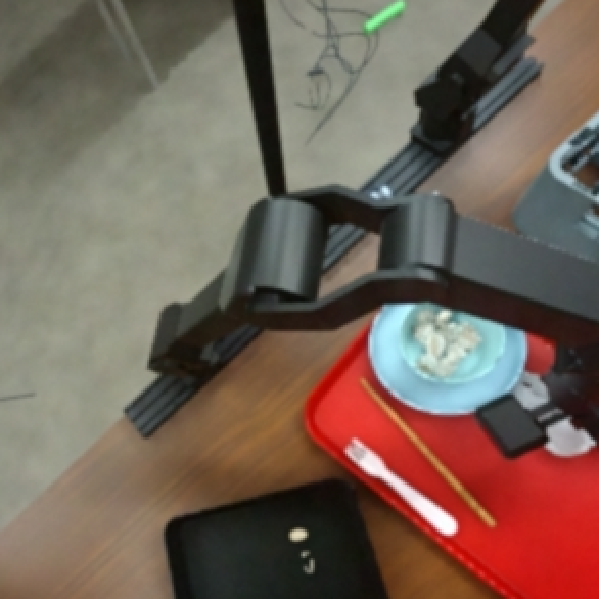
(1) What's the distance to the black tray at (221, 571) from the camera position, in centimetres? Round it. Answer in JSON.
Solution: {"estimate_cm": 49}
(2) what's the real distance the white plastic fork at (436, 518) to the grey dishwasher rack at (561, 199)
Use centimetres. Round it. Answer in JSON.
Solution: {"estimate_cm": 41}
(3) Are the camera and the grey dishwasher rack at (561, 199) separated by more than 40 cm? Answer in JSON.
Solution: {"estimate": true}
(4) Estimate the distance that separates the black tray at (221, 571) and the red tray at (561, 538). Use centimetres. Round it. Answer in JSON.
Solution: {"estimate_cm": 42}
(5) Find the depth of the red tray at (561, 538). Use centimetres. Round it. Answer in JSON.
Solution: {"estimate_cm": 49}
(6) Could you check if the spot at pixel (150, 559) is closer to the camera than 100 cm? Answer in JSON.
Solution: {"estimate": true}
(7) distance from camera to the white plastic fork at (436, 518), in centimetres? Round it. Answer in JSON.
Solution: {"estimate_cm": 50}
